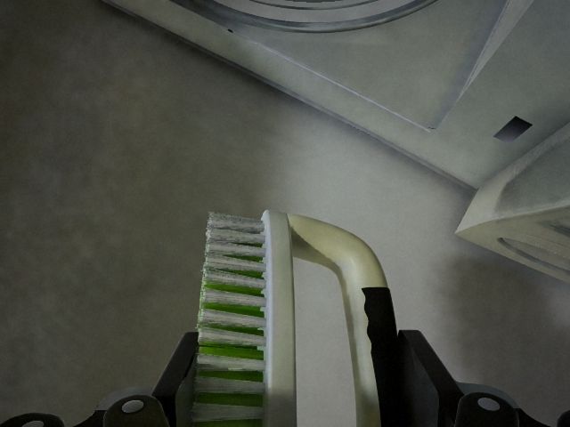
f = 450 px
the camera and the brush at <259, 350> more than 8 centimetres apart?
yes
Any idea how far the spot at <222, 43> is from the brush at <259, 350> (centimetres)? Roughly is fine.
24 centimetres
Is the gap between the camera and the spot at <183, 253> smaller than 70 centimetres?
yes
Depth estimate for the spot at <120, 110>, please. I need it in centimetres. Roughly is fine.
33 centimetres
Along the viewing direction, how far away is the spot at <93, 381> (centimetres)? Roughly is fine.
28 centimetres
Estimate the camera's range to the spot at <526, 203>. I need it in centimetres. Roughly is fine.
22 centimetres
